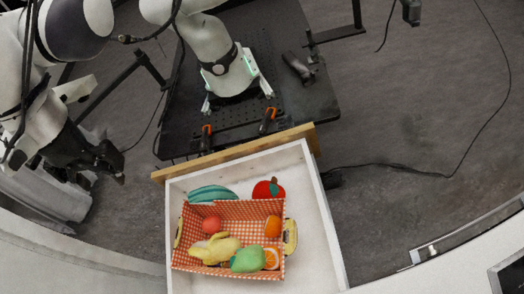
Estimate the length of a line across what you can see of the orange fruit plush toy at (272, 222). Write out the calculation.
Actual size ~ 5.3 cm
Edge pixels: (272, 214), (272, 237)
Apparent size = 237 - 214 = 23 px
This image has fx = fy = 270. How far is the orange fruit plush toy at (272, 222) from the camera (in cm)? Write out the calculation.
Distance from the camera = focal length * actual size / apparent size = 270 * 5.3 / 23 = 62.2 cm
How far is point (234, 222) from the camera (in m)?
0.690
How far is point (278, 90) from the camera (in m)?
0.841
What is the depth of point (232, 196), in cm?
67.9
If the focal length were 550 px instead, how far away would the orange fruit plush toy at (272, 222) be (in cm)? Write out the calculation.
Distance from the camera = focal length * actual size / apparent size = 550 * 5.3 / 23 = 126.7 cm
